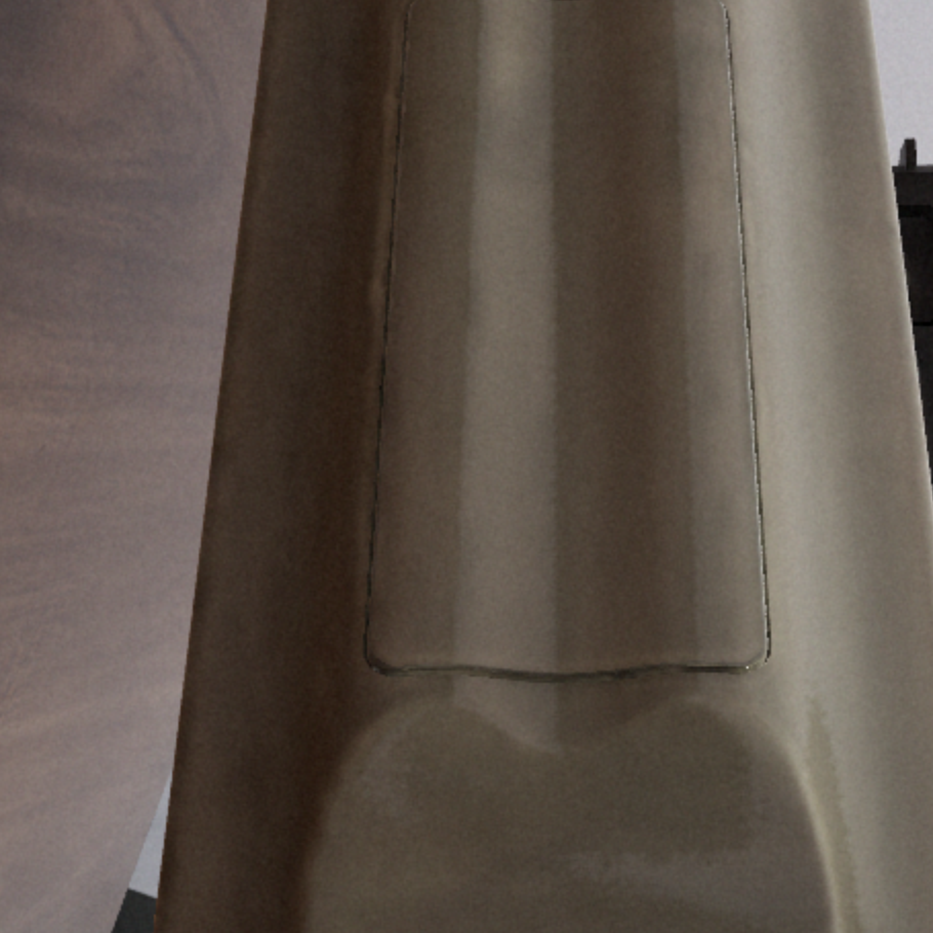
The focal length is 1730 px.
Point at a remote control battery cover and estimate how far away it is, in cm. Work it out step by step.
Location: (597, 487)
Edge pixels: (389, 308), (745, 308)
Size in pixels = 745 - 389 = 356 px
True size: about 2.3 cm
Distance from the camera = focal length * true size / size in pixels = 1730 * 2.3 / 356 = 11.2 cm
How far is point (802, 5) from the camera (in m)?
0.137
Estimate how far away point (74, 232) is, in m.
0.309
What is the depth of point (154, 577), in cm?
48.2
